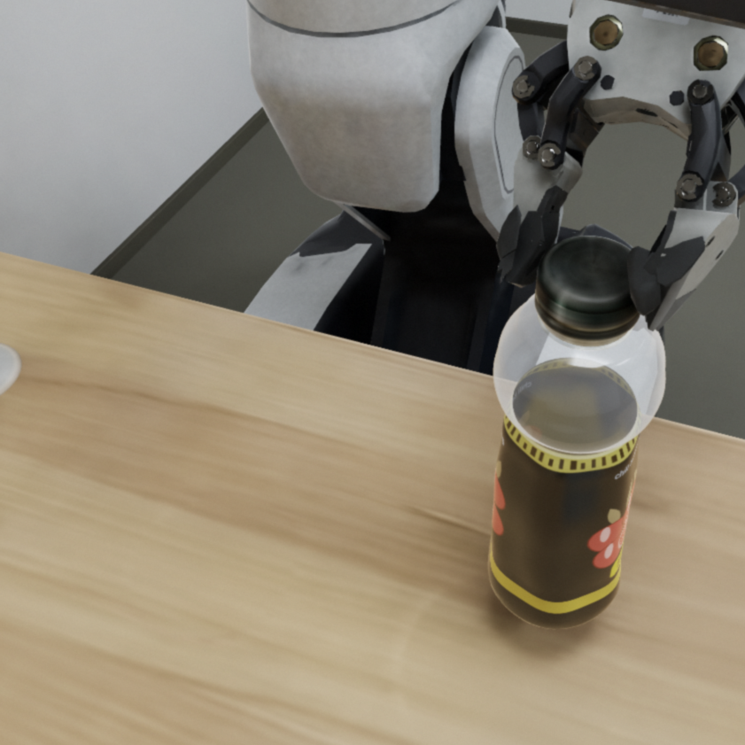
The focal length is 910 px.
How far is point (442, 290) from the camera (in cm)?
125.7
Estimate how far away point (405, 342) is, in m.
1.28
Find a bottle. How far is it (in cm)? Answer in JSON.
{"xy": [547, 518], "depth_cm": 40.8}
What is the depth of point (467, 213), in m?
1.18
